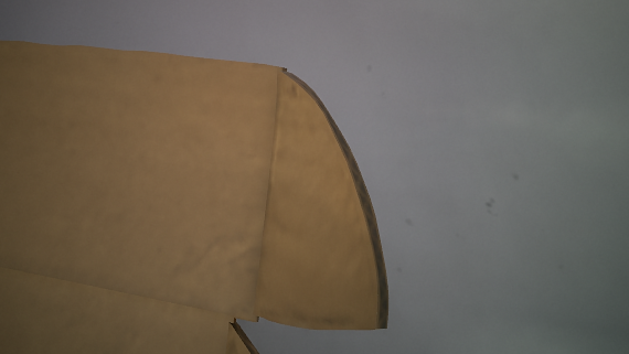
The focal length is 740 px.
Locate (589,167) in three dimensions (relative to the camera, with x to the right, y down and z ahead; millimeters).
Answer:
(92, -3, 248)

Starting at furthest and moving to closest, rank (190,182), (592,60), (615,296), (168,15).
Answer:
(168,15) → (592,60) → (615,296) → (190,182)

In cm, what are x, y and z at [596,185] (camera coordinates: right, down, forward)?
(9.3, 0.3, 24.5)

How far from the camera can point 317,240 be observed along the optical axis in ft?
0.40

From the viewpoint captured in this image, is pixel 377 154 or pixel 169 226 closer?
pixel 169 226

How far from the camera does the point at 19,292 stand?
0.15 metres

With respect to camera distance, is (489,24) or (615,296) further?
(489,24)

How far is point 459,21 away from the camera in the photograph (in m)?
0.28

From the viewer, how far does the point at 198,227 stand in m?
0.14

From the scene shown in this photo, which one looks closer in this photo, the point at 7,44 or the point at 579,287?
the point at 7,44

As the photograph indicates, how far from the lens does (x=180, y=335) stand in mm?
143

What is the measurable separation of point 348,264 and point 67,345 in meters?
0.07

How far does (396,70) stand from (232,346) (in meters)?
0.17

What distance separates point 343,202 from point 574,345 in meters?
0.14

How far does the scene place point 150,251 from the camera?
145 mm

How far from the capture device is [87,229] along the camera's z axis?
15.0cm

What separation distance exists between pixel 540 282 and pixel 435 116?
0.07m

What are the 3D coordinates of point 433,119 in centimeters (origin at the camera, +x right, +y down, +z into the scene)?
(4.3, -2.1, 26.9)

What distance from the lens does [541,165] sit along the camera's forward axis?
252mm

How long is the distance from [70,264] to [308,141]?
60 mm

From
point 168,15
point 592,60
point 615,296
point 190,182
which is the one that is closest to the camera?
point 190,182

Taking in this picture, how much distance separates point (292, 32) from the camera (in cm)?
29.9

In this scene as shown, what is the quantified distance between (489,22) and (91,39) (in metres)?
0.17
